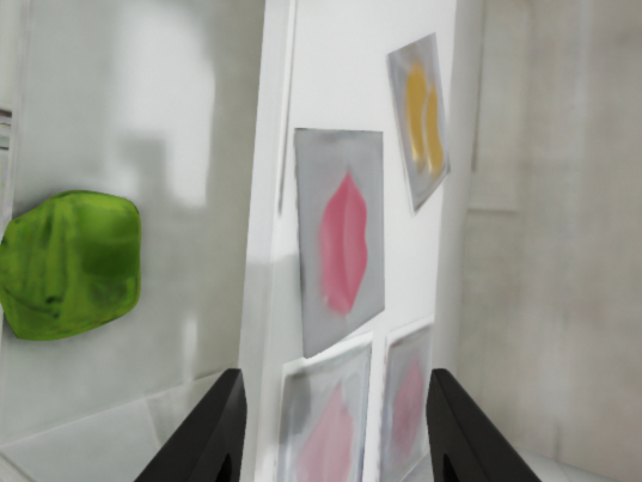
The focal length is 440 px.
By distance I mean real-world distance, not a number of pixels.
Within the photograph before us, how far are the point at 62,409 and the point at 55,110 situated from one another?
244 mm

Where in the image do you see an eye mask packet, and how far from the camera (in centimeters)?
(419, 87), 28.6 centimeters

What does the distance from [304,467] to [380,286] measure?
0.104 metres

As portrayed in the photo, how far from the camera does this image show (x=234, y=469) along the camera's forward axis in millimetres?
88

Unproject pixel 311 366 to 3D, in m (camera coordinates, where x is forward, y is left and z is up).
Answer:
(0.216, 0.004, -0.059)

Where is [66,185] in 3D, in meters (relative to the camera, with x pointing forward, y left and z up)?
(0.360, 0.206, 0.047)

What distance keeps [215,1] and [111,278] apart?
0.307m

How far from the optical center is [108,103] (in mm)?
379

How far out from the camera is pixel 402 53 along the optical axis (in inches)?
10.44

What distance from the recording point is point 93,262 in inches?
13.77

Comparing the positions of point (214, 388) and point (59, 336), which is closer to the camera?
point (214, 388)

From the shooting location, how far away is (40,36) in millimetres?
330

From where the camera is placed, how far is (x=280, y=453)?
0.667ft

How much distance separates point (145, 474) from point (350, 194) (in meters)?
0.178

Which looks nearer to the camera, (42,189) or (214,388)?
(214,388)

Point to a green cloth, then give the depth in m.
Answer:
[66, 282], 0.335 m

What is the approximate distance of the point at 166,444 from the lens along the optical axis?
69 mm

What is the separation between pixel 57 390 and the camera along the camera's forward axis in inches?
14.82
